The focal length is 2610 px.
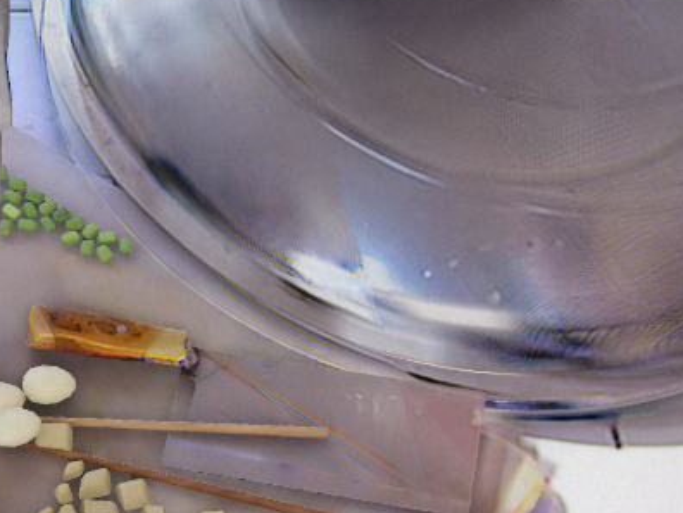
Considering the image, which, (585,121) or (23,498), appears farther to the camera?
(585,121)

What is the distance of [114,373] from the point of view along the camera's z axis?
1.600 meters

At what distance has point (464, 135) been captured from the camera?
1.665m

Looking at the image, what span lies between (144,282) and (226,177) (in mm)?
85

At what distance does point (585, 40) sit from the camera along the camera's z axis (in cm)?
172.7

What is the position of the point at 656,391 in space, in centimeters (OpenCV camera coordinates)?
(19.7, 8.4, 164.2)

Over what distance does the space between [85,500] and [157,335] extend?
0.381ft

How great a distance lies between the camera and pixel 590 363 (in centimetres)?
163.6

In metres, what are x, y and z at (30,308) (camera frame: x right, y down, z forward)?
(-0.194, 0.032, 1.623)

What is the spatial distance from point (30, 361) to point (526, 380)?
12.16 inches

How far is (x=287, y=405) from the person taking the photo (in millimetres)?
1597

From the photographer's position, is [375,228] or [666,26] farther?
[666,26]

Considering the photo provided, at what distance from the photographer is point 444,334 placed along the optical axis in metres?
1.619

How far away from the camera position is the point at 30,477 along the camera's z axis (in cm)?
154.7

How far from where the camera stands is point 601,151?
167.1 centimetres

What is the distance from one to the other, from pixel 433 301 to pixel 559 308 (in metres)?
0.079
